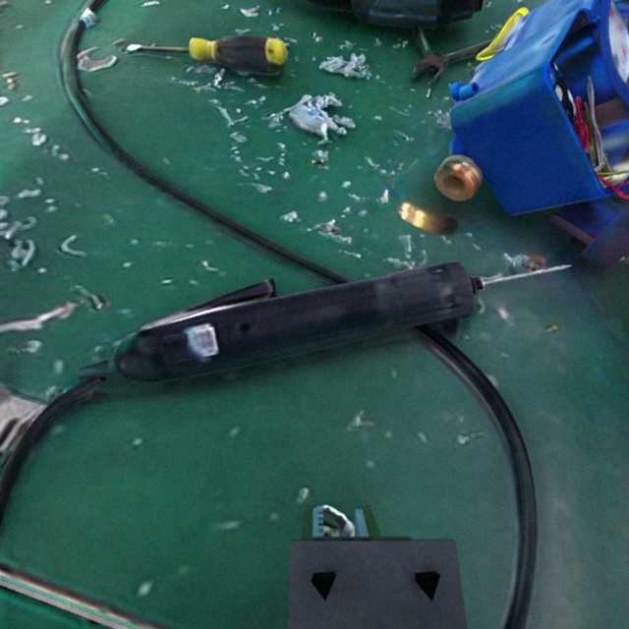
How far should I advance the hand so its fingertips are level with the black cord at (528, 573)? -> 22 millimetres
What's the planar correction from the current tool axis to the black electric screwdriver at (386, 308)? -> 31 millimetres to the right, 95 millimetres up
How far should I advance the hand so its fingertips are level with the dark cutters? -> 210 millimetres
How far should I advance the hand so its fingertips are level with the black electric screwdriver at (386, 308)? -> 53 millimetres
